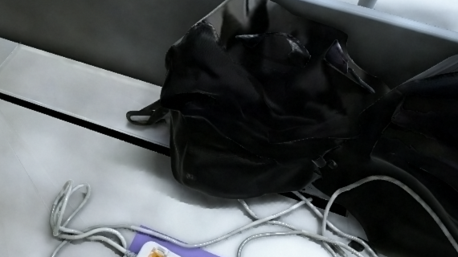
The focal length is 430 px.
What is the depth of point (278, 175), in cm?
85.9
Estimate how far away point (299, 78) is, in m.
0.734
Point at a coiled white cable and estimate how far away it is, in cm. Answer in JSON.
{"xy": [57, 227], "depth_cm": 82.6}
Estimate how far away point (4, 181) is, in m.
0.956
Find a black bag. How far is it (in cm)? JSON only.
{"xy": [277, 96], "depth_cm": 72.6}
